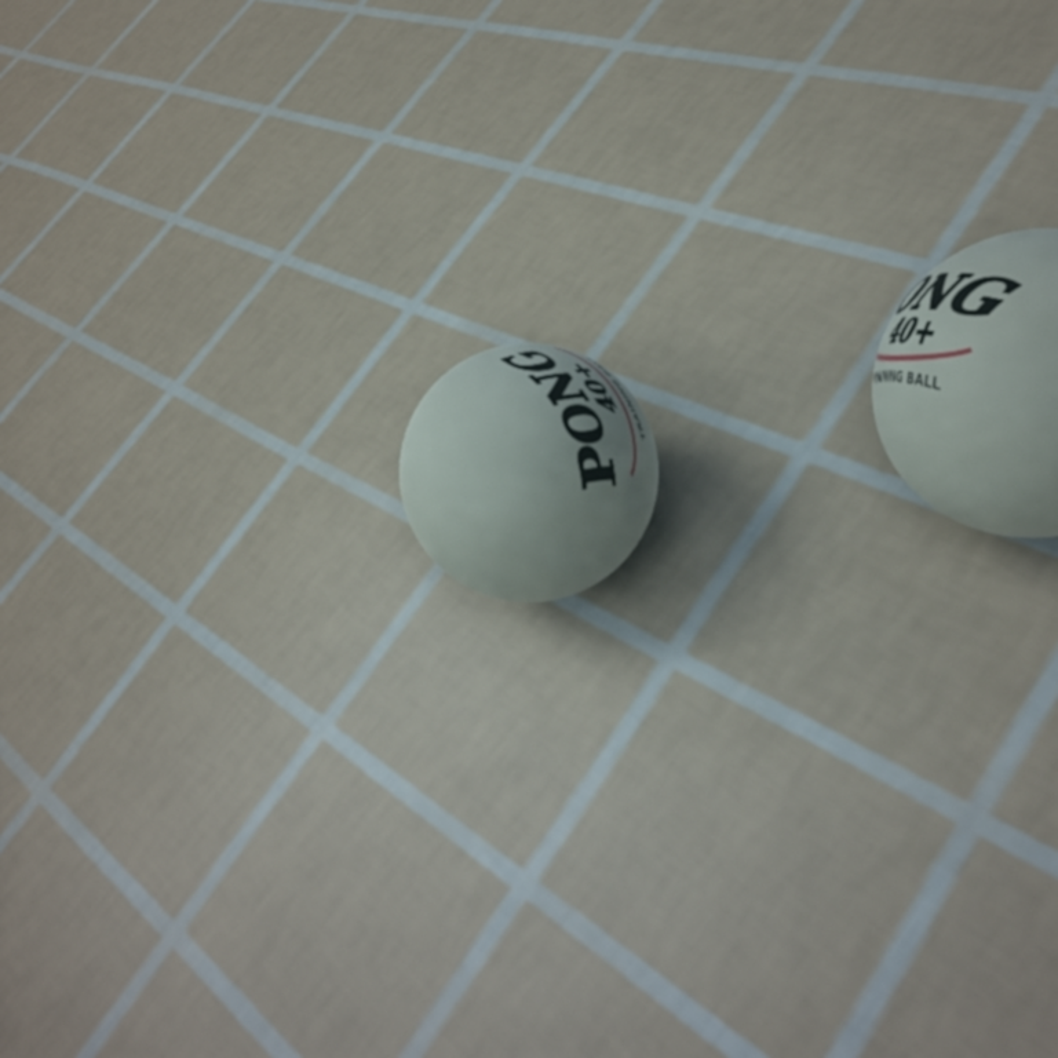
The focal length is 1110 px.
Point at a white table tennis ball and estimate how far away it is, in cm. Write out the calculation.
Position in the image: (514, 451)
Edges: (399, 472), (658, 472)
Size in pixels = 658 − 399 = 259 px
Real size ≈ 3.8 cm
Depth = focal length × real size / size in pixels = 1110 × 3.8 / 259 = 16.3 cm
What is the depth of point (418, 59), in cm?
28.4
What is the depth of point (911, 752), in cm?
14.9
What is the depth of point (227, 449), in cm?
23.7
